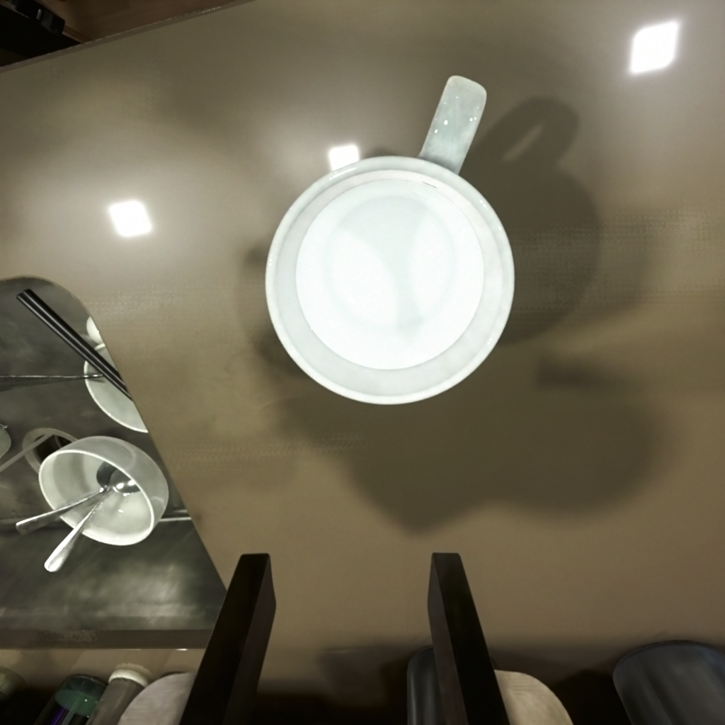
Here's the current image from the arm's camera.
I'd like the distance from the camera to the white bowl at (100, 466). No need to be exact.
Looks like 0.47m.
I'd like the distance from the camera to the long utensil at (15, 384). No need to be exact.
Looks like 0.34m.
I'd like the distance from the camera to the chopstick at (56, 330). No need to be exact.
Looks like 0.35m.
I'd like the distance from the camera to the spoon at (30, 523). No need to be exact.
Looks like 0.49m.
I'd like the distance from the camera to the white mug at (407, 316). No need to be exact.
Looks like 0.16m.
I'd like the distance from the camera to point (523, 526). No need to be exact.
Looks like 0.27m.
